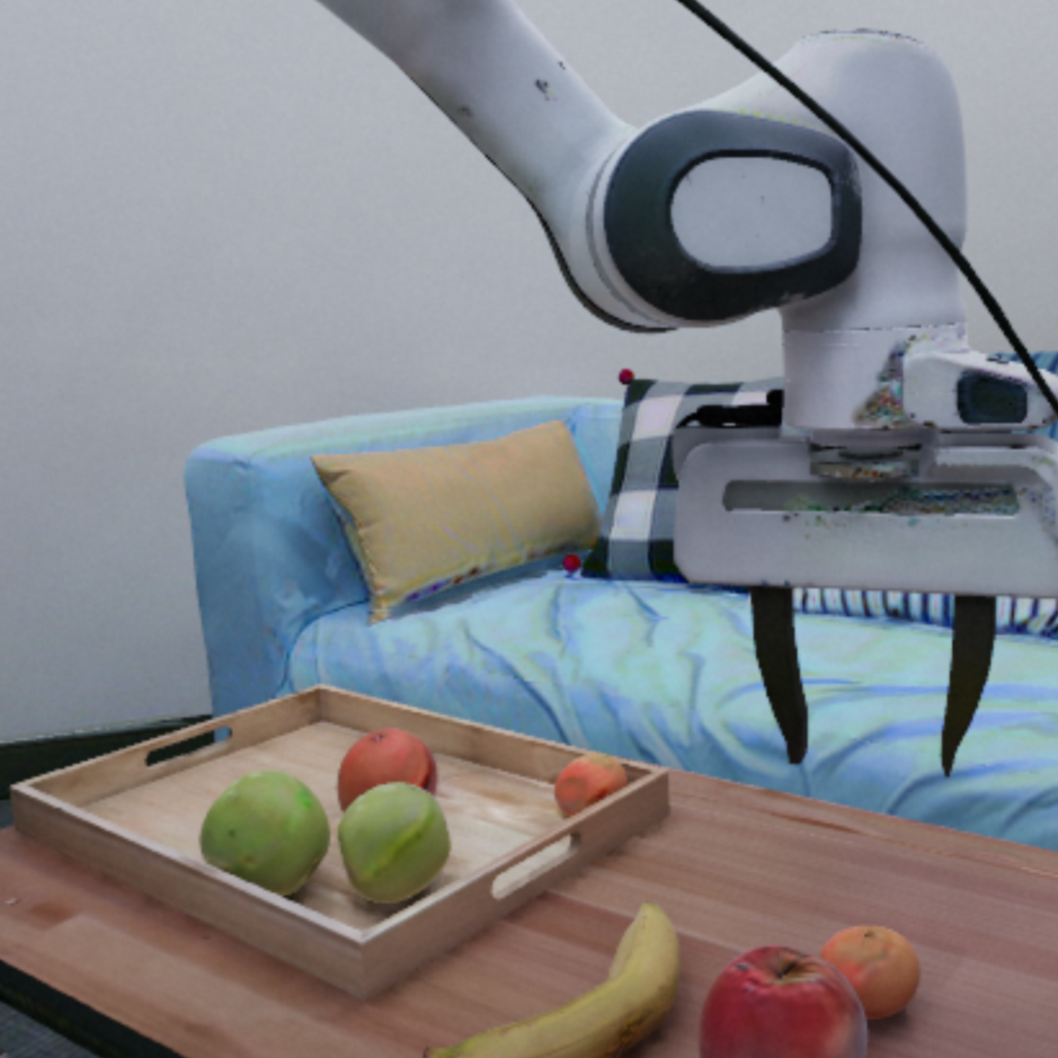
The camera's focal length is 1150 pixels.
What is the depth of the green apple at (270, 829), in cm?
73.5
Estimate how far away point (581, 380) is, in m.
2.451
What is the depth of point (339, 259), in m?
2.258
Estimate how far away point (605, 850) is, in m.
0.806
